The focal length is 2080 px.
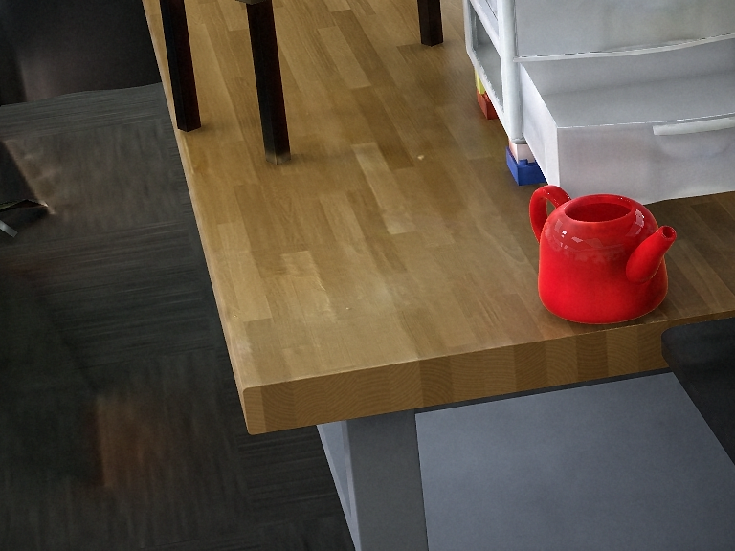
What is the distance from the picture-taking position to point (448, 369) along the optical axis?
1756 millimetres

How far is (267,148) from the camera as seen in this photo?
221.0 cm

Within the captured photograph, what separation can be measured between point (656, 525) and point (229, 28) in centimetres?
83.4

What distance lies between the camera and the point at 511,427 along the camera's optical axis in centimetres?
286.6

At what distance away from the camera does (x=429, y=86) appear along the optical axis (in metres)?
2.394

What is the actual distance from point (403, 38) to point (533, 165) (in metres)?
0.536

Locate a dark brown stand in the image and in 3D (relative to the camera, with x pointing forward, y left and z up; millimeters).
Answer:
(272, 148), at (2202, 101, 134)

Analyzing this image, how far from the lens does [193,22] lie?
8.945 ft

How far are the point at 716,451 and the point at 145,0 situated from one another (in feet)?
3.222

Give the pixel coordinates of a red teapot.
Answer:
(590, 240)

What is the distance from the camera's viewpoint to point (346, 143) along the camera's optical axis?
2249 mm

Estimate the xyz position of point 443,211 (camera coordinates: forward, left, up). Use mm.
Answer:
(2043, -75, 62)

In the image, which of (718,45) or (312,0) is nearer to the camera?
(718,45)

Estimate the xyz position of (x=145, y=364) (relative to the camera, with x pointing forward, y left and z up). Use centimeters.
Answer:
(345.1, 36.8, -14.9)

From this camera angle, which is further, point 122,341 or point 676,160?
point 122,341

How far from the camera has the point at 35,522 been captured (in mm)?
3004

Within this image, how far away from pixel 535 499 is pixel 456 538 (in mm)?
131

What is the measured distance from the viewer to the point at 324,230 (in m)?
2.030

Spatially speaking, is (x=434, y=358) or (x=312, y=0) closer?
(x=434, y=358)
